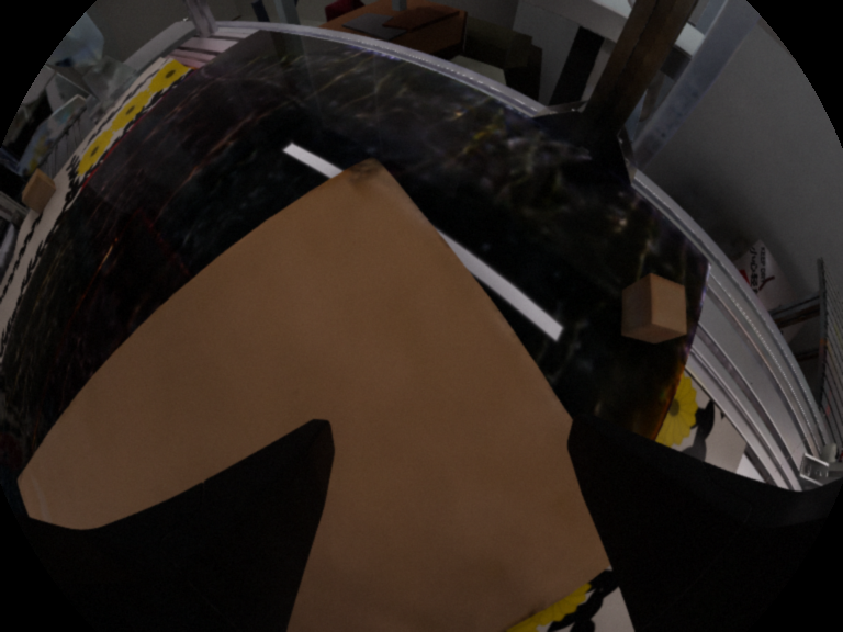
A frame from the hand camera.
Prompt: Figure out the distance from the fingertips to the wooden block at pixel (656, 301). (Unit: millimeters) Just the number.
Response: 141

Prompt: Figure out the distance from the fingertips to point (120, 475). (Unit: millimeters) Just the number.
Response: 246

Prompt: Figure out the distance from the fingertips to point (503, 169). (Unit: millimeters) Just the number.
Response: 183

